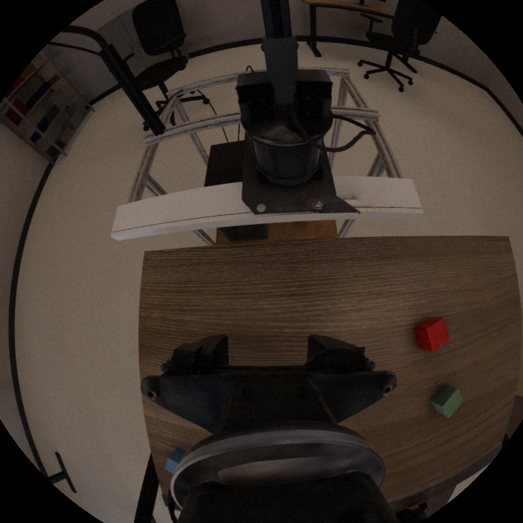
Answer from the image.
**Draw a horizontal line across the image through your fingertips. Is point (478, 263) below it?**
No.

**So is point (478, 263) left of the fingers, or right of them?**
Right.

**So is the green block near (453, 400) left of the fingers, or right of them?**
Right.

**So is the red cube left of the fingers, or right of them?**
Right.

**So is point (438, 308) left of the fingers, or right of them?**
Right.

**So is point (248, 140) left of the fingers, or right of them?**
Left.

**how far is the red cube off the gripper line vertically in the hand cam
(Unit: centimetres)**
Down: 2.3 centimeters.

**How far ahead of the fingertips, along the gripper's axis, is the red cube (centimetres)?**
3.6 centimeters.

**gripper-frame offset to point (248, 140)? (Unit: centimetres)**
Left: 2.5 centimeters, up: 27.2 centimeters, forward: 13.4 centimeters.

